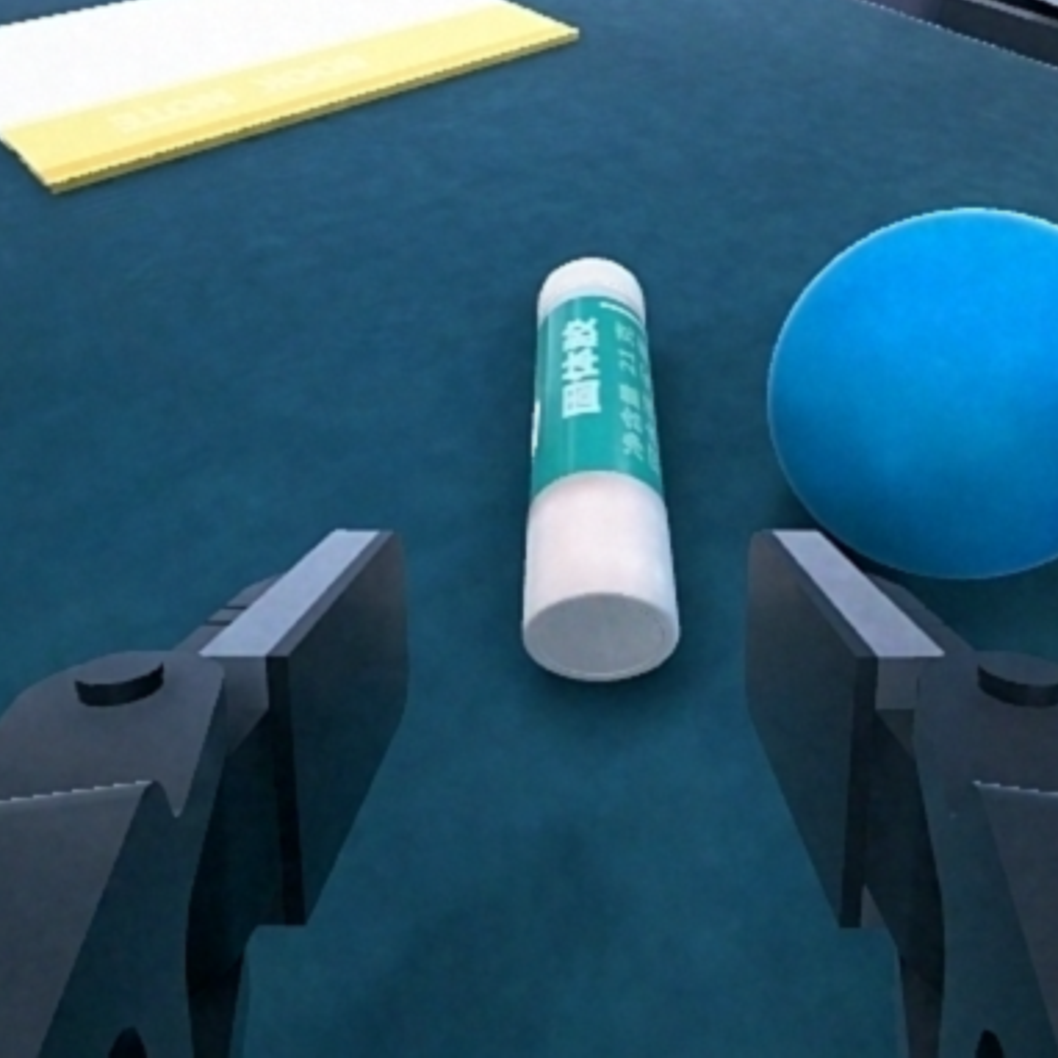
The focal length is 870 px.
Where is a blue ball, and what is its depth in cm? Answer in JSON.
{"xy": [981, 447], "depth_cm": 12.5}
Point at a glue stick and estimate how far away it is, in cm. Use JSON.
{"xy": [602, 416], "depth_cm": 15.9}
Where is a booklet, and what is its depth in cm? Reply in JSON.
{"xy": [258, 76], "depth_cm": 32.2}
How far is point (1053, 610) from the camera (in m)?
0.162
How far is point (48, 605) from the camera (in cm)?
15.7
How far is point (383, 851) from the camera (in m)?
0.128
